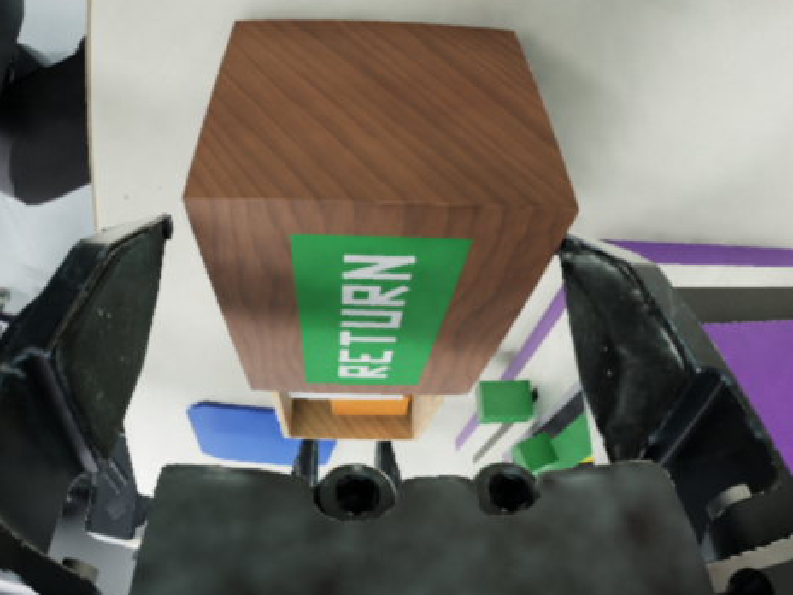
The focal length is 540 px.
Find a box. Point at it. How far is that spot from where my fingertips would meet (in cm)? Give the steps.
Where the fingertips would meet: at (366, 233), depth: about 11.0 cm
Box: at (354, 183), depth: about 8.7 cm
Ahead = object depth - fingertip depth = 8.7 - 11.0 = -2.3 cm
Right of the fingertips: about -0.4 cm
Down from the fingertips: about -0.8 cm
Total distance = sqrt(ahead^2 + right^2 + down^2) = sqrt((-2.3)^2 + (-0.4)^2 + (-0.8)^2) = 2.5 cm
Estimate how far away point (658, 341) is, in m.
0.067
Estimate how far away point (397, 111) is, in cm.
9.8
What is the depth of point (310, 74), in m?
0.105
